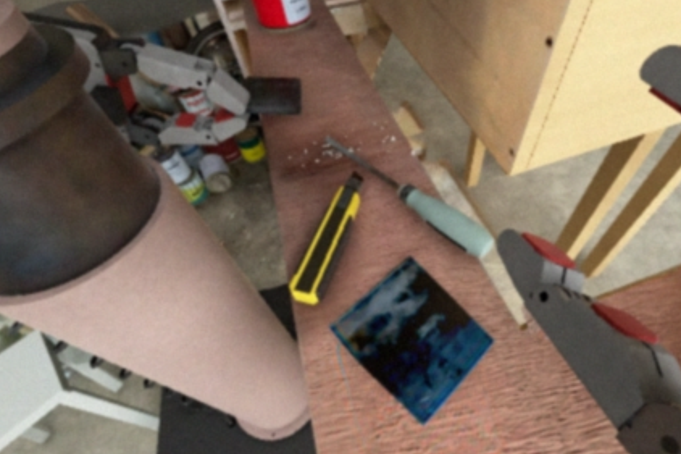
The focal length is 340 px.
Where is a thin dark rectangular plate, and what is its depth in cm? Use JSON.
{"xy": [265, 89], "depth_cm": 50.0}
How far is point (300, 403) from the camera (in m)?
0.67
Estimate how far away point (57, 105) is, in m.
0.19
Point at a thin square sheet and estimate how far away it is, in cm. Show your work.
Position in the image: (401, 325)
Endpoints: (368, 292), (459, 384)
Size in the image = √((459 − 368)² + (384 − 292)²) = 129 px
Actual size ≈ 9.9 cm
Depth = focal length × actual size / size in the image = 340 × 9.9 / 129 = 26.1 cm
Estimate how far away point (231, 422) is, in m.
0.70
